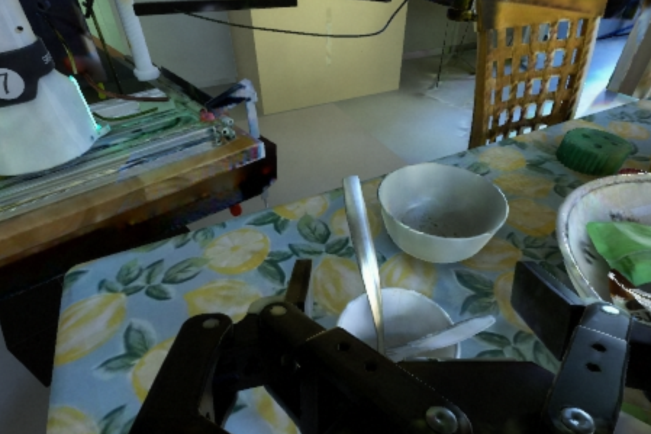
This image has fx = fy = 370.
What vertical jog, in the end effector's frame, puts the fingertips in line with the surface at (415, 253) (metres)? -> 0.089 meters down
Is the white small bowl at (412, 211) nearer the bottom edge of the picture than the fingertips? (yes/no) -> no
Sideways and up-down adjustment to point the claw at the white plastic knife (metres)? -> 0.049 meters right; 0.055 meters down
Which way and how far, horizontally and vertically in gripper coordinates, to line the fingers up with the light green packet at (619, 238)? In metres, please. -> 0.276 meters right; 0.072 meters down
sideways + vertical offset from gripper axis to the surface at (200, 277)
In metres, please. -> 0.186 meters left; 0.117 meters down
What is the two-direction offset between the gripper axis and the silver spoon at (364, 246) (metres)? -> 0.012 meters left; 0.030 meters down
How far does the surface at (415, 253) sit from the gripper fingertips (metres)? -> 0.247 meters
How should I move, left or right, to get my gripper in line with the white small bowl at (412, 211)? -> right
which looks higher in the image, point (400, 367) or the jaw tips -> the jaw tips
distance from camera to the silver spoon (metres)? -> 0.275 meters
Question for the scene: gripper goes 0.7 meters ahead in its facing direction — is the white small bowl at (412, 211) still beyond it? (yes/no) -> no
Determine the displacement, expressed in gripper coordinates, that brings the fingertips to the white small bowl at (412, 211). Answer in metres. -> 0.067 meters right; 0.069 meters down; 0.316 meters forward
